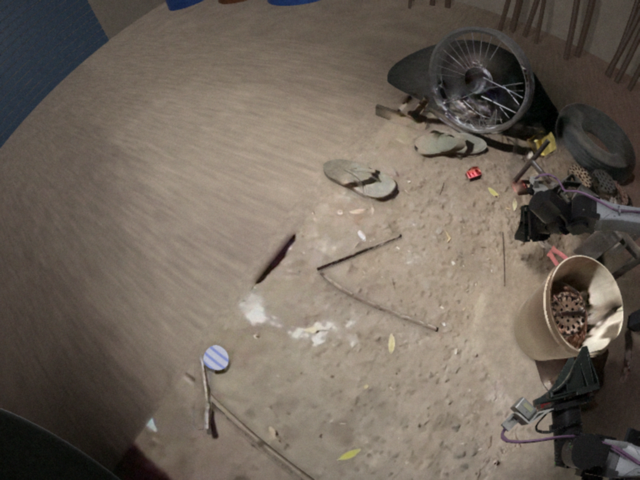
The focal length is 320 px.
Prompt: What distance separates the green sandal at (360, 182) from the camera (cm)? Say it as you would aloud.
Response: one hundred five centimetres

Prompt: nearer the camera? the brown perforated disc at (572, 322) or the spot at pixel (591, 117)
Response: the brown perforated disc at (572, 322)

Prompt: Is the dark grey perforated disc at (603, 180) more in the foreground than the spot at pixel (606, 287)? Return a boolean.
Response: false

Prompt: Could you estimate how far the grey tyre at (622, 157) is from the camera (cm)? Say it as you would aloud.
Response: eighty-eight centimetres

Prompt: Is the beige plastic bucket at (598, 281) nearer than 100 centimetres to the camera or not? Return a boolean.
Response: true

